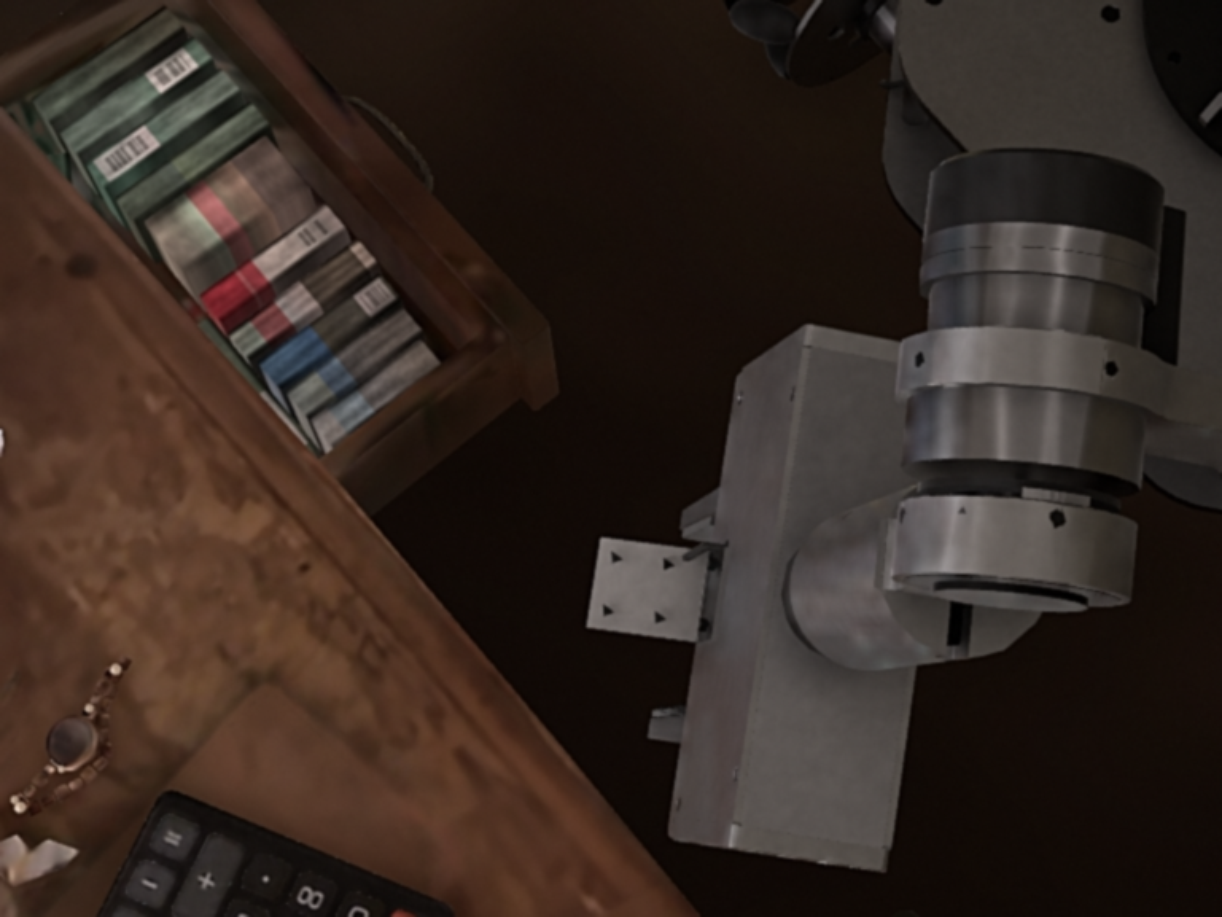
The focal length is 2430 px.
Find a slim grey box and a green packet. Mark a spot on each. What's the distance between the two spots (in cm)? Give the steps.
Slim grey box: pixel (377, 344), depth ≈ 124.3 cm
Green packet: pixel (186, 161), depth ≈ 128.2 cm
Gap across the image ≈ 14.4 cm
Depth gap = 128.2 - 124.3 = 3.9 cm
Total distance = √(gap across the image² + depth gap²) = √(14.4² + 3.9²) = 14.9 cm
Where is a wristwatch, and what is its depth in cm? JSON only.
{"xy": [70, 752], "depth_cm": 93.2}
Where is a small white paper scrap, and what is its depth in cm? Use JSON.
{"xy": [13, 862], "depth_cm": 92.5}
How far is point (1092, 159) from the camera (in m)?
0.508
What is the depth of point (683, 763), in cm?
71.3
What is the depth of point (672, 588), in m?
0.717
